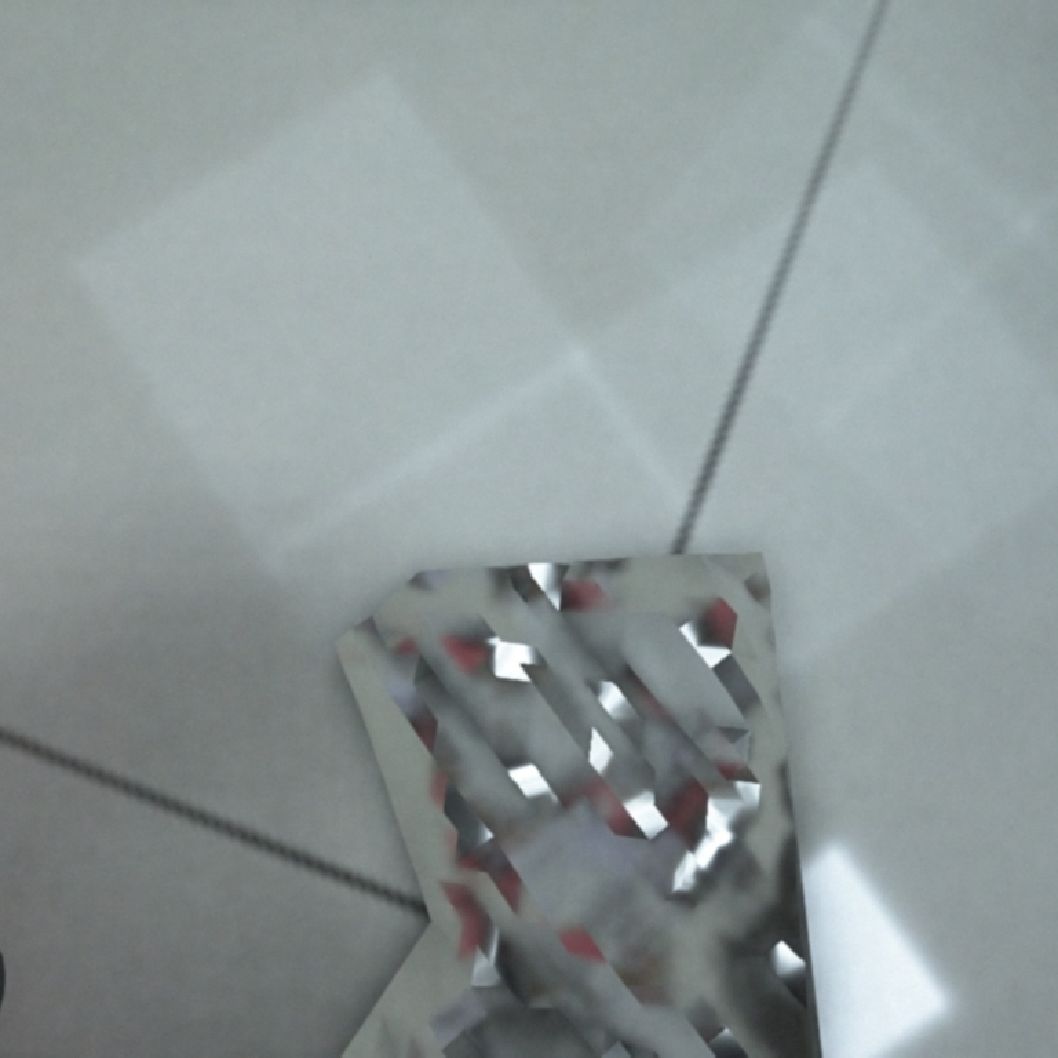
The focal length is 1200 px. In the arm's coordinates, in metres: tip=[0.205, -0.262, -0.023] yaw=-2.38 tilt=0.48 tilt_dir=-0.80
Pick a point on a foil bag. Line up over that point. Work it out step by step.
Foil bag: at (543, 725)
Spot straight below the gripper: (540, 858)
Error right in the picture ≈ 0.000 m
Error up in the picture ≈ 0.019 m
Picture right, in the arm's axes = (cos(yaw), sin(yaw)) = (cos(-2.38), sin(-2.38)) = (-0.724, -0.690)
Picture up, in the arm's axes = (-sin(yaw), cos(yaw)) = (0.690, -0.724)
Move = error right · picture right + error up · picture up = 0.000 · (-0.724, -0.690) + 0.019 · (0.690, -0.724) = (0.013, -0.014) m
Goal = tip + move = (0.205, -0.262) + (0.013, -0.014) = (0.218, -0.276) m
Length of the move = √(0.013² + (-0.014)²) = 0.019 m
Lined up to begin with (within 0.02 m)? 0.019 < 0.02, so yes
